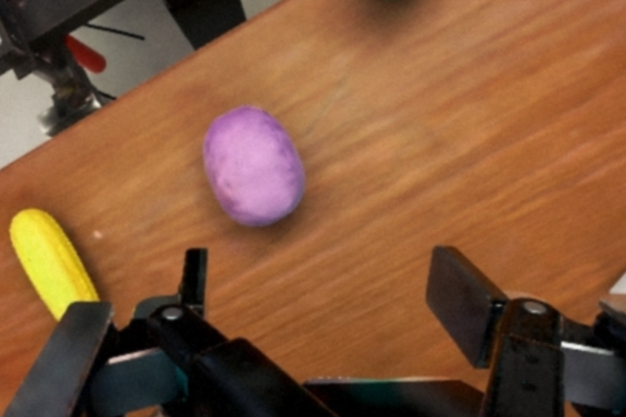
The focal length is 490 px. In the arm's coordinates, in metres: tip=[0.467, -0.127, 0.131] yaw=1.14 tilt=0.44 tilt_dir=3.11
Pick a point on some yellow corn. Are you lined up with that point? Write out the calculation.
Yellow corn: pixel (57, 259)
Spot straight below the gripper: (314, 248)
Gap right in the picture ≈ -0.159 m
Gap up in the picture ≈ -0.005 m
Picture right, in the arm's axes = (cos(yaw), sin(yaw)) = (cos(1.14), sin(1.14)) = (0.418, 0.909)
Picture up, in the arm's axes = (-sin(yaw), cos(yaw)) = (-0.909, 0.418)
Move = gap right * picture right + gap up * picture up = -0.159 * (0.418, 0.909) + (-0.005) * (-0.909, 0.418) = (-0.062, -0.147) m
Target = tip + move = (0.467, -0.127) + (-0.062, -0.147) = (0.405, -0.274) m
Length of the move = sqrt((-0.062)^2 + (-0.147)^2) = 0.160 m
Lined up (within 0.02 m)? 0.160 >= 0.02, so no
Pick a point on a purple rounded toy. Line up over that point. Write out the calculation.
Purple rounded toy: pixel (248, 139)
Spot straight below the gripper: (314, 248)
Gap right in the picture ≈ -0.034 m
Gap up in the picture ≈ 0.060 m
Picture right, in the arm's axes = (cos(yaw), sin(yaw)) = (cos(1.14), sin(1.14)) = (0.418, 0.909)
Picture up, in the arm's axes = (-sin(yaw), cos(yaw)) = (-0.909, 0.418)
Move = gap right * picture right + gap up * picture up = -0.034 * (0.418, 0.909) + 0.060 * (-0.909, 0.418) = (-0.069, -0.006) m
Target = tip + move = (0.467, -0.127) + (-0.069, -0.006) = (0.398, -0.133) m
Length of the move = sqrt((-0.069)^2 + (-0.006)^2) = 0.069 m
Lined up to begin with (within 0.02 m)? 0.069 >= 0.02, so no
